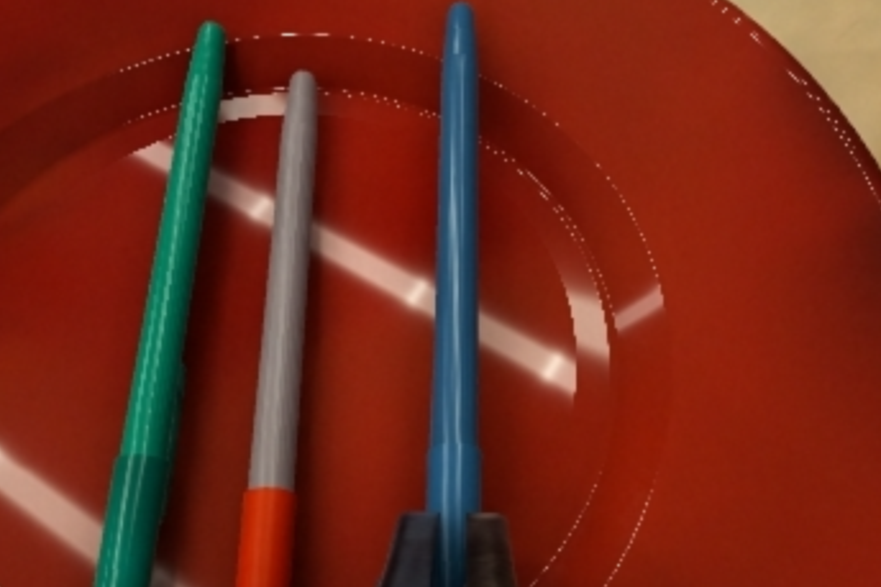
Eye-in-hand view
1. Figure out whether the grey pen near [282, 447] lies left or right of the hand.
Left.
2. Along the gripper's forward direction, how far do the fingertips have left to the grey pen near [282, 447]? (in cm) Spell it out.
Two centimetres.
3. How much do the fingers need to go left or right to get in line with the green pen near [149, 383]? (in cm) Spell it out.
Six centimetres left.
